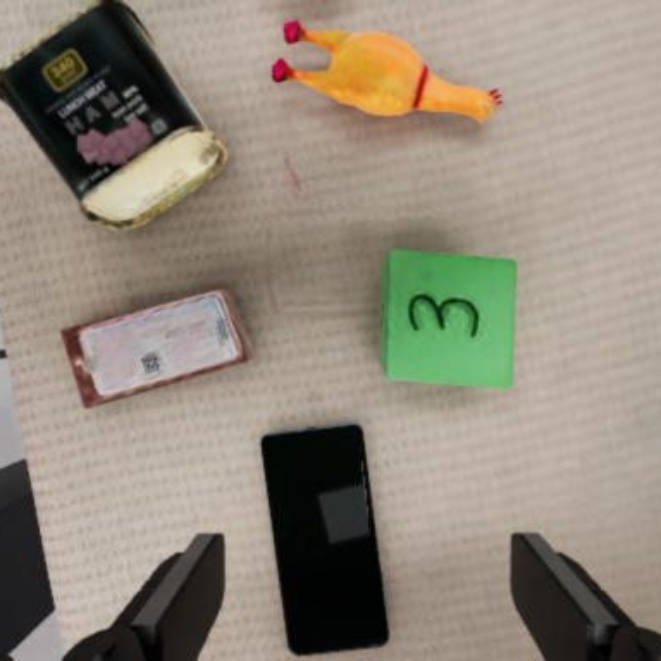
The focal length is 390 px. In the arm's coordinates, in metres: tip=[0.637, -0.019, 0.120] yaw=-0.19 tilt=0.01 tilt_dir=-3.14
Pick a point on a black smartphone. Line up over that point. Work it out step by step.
Black smartphone: at (341, 618)
Where the gripper would land: (361, 419)
Error right in the image ~ -0.013 m
Error up in the image ~ -0.142 m
Image right, in the arm's axes = (cos(yaw), sin(yaw)) = (cos(-0.19), sin(-0.19)) = (0.982, -0.189)
Image up, in the arm's axes = (-sin(yaw), cos(yaw)) = (0.189, 0.982)
Move = error right * image right + error up * image up = -0.013 * (0.982, -0.189) + (-0.142) * (0.189, 0.982) = (-0.040, -0.137) m
Target = tip + move = (0.637, -0.019) + (-0.040, -0.137) = (0.597, -0.156) m
Length of the move = sqrt((-0.040)**2 + (-0.137)**2) = 0.143 m
Lined up to begin with (within 0.02 m)? 0.143 >= 0.02, so no
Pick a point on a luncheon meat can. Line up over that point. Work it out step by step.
Luncheon meat can: at (95, 107)
Where the gripper would land: (361, 419)
Error right in the image ~ -0.154 m
Error up in the image ~ 0.193 m
Image right, in the arm's axes = (cos(yaw), sin(yaw)) = (cos(-0.19), sin(-0.19)) = (0.982, -0.189)
Image up, in the arm's axes = (-sin(yaw), cos(yaw)) = (0.189, 0.982)
Move = error right * image right + error up * image up = -0.154 * (0.982, -0.189) + 0.193 * (0.189, 0.982) = (-0.115, 0.219) m
Target = tip + move = (0.637, -0.019) + (-0.115, 0.219) = (0.522, 0.200) m
Length of the move = sqrt((-0.115)**2 + 0.219**2) = 0.247 m
Lined up to begin with (within 0.02 m)? 0.247 >= 0.02, so no
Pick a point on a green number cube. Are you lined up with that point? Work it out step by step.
Green number cube: at (419, 334)
Where the gripper would land: (361, 419)
Error right in the image ~ 0.030 m
Error up in the image ~ 0.064 m
Image right, in the arm's axes = (cos(yaw), sin(yaw)) = (cos(-0.19), sin(-0.19)) = (0.982, -0.189)
Image up, in the arm's axes = (-sin(yaw), cos(yaw)) = (0.189, 0.982)
Move = error right * image right + error up * image up = 0.030 * (0.982, -0.189) + 0.064 * (0.189, 0.982) = (0.042, 0.057) m
Target = tip + move = (0.637, -0.019) + (0.042, 0.057) = (0.679, 0.038) m
Length of the move = sqrt(0.042**2 + 0.057**2) = 0.071 m
Lined up (within 0.02 m)? 0.071 >= 0.02, so no
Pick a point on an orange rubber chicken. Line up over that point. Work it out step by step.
Orange rubber chicken: at (398, 80)
Where the gripper would land: (361, 419)
Error right in the image ~ 0.022 m
Error up in the image ~ 0.221 m
Image right, in the arm's axes = (cos(yaw), sin(yaw)) = (cos(-0.19), sin(-0.19)) = (0.982, -0.189)
Image up, in the arm's axes = (-sin(yaw), cos(yaw)) = (0.189, 0.982)
Move = error right * image right + error up * image up = 0.022 * (0.982, -0.189) + 0.221 * (0.189, 0.982) = (0.063, 0.213) m
Target = tip + move = (0.637, -0.019) + (0.063, 0.213) = (0.700, 0.194) m
Length of the move = sqrt(0.063**2 + 0.213**2) = 0.222 m
Lined up to begin with (within 0.02 m)? 0.222 >= 0.02, so no
